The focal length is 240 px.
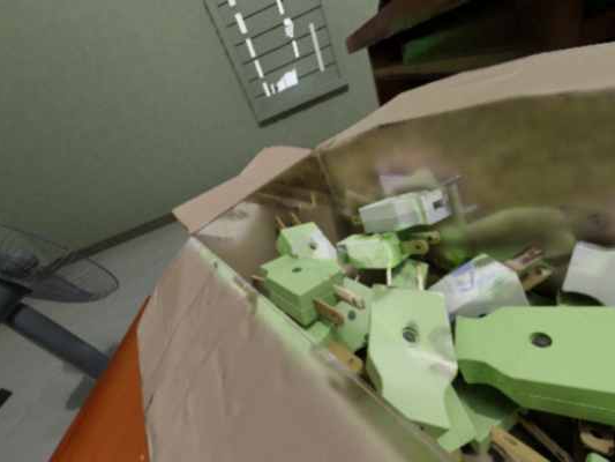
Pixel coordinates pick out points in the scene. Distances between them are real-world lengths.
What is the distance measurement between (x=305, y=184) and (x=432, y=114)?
9.6 centimetres

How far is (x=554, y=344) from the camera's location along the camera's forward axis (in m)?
0.072

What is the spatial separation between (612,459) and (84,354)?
1.026 m

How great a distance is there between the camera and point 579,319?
0.074 m

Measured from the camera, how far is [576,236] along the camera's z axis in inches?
3.90

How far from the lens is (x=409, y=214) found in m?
0.124

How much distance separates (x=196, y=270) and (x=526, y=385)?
12.5cm

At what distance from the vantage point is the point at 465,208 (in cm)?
12.6

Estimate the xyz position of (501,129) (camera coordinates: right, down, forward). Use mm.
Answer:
(73, -38, 91)

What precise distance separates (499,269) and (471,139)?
55 millimetres

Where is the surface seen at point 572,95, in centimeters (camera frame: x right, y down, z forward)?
(8.3, -4.2, 7.5)

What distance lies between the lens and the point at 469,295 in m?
0.097

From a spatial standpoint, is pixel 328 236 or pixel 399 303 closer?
pixel 399 303

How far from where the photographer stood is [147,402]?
89mm

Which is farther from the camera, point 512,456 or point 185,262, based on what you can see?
point 185,262

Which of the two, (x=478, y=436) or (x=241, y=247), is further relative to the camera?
(x=241, y=247)

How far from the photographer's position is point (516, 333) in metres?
0.080
